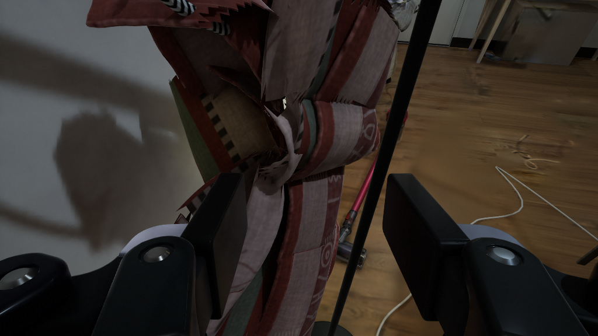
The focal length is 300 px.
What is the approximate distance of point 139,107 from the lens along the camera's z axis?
23.8 centimetres

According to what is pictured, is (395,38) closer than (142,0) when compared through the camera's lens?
No

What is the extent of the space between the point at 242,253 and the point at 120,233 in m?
0.14

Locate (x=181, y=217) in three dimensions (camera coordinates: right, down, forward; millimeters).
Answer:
(-72, 30, 182)

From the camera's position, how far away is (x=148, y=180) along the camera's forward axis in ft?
0.86

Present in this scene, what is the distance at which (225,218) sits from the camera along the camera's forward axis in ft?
0.23

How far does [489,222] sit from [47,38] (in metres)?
1.71

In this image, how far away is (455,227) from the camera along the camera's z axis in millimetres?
63

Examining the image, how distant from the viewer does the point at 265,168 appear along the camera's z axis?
0.15 meters

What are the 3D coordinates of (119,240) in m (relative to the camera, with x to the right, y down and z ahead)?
(-0.144, 0.058, 0.238)

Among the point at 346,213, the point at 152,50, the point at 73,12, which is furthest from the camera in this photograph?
the point at 346,213

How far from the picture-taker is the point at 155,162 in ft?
0.88

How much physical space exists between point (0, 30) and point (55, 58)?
0.03m

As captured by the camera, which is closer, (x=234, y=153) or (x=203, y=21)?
(x=203, y=21)

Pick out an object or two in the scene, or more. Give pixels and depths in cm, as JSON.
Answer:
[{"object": "black lamp stand", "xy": [403, 88], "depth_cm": 33.5}]

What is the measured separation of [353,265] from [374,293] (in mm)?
720

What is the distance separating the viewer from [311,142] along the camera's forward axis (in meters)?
0.15

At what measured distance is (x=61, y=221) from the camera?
186 mm
